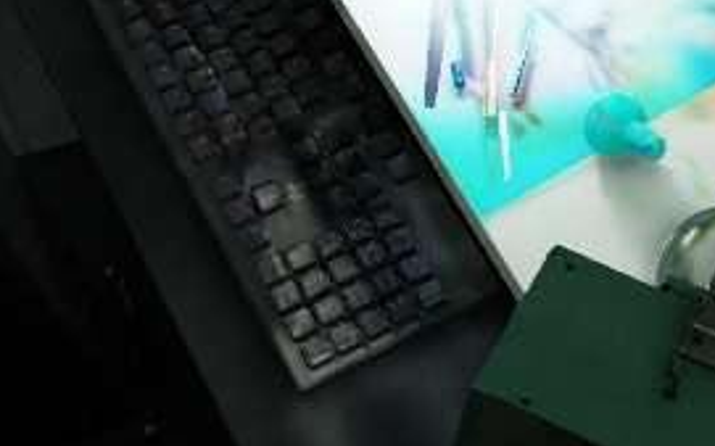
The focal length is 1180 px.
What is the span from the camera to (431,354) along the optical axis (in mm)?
827

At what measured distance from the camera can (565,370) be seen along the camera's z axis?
414mm

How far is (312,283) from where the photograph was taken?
0.833 metres

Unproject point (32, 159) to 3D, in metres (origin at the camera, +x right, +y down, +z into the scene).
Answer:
(-0.308, -0.058, 1.181)

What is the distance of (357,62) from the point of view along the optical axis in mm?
923

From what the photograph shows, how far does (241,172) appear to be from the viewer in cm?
88.4

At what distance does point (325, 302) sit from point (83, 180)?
0.427 metres

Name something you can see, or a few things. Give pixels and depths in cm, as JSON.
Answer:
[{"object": "turquoise blower bulb", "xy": [613, 133], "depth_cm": 66.6}, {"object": "black keyboard", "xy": [280, 122], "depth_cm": 89.6}]

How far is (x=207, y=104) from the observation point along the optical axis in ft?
2.966

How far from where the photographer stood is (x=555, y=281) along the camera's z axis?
1.467 ft

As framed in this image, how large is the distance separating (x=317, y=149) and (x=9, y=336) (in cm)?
25.2

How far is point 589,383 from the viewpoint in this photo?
41.1 centimetres

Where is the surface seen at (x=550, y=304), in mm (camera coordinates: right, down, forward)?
(72, 31, 437)
